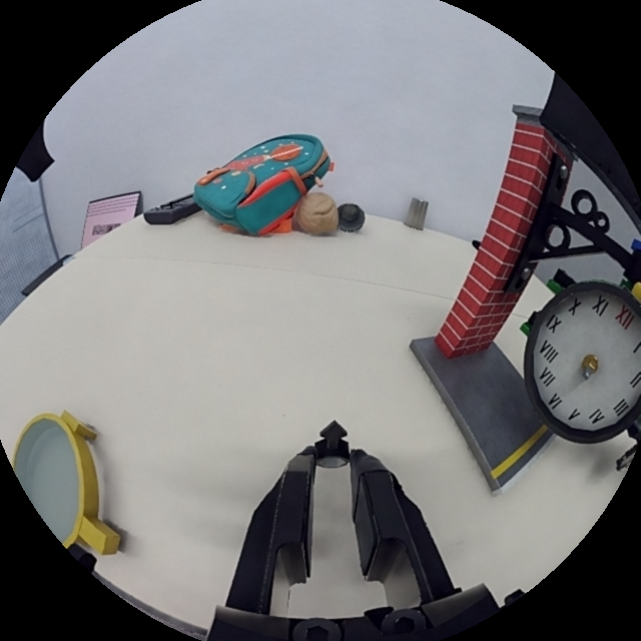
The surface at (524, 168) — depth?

Around 87 mm.

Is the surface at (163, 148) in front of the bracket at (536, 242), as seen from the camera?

No.

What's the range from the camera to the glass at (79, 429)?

Around 81 mm.

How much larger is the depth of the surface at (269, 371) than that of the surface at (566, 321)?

Around 85 mm.

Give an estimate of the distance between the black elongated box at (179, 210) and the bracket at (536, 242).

Around 574 mm.

